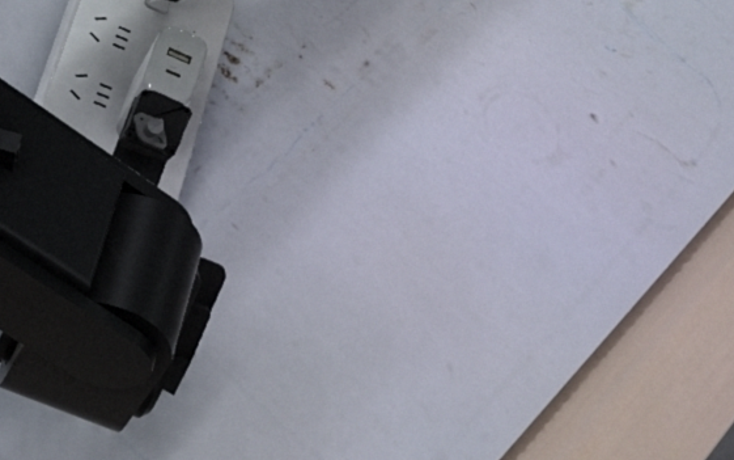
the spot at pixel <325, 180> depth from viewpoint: 1.32 m
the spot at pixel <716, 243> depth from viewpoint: 1.44 m
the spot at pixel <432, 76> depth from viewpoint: 1.39 m
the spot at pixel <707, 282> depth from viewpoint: 1.42 m
